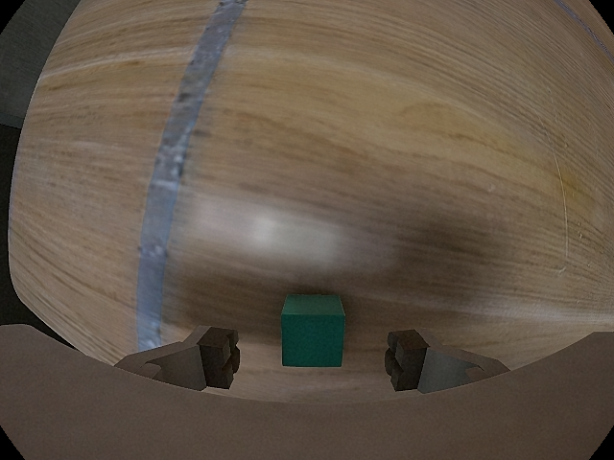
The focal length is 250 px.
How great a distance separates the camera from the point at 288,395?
12.1 cm

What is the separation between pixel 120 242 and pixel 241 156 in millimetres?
88

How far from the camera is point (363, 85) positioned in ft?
0.36

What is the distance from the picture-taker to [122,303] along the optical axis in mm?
120

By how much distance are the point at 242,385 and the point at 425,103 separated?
184mm

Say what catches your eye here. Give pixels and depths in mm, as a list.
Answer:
- teal block [299, 327]: 92 mm

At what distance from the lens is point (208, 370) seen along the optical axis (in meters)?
0.07

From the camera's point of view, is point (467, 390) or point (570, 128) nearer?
point (467, 390)

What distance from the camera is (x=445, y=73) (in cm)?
10.7

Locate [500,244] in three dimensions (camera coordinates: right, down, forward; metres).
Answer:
(0.110, 0.008, 0.113)

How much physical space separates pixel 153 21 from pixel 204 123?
10.5 cm

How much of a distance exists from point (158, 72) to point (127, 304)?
0.14 meters

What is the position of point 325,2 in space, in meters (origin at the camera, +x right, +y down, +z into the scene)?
(0.011, -0.135, 0.105)

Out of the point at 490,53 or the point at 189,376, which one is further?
the point at 490,53

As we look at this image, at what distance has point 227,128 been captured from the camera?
11.2 centimetres

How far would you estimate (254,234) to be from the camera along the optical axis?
11.5 centimetres

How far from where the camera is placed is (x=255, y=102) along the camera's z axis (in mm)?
111

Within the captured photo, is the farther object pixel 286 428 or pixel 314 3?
pixel 314 3
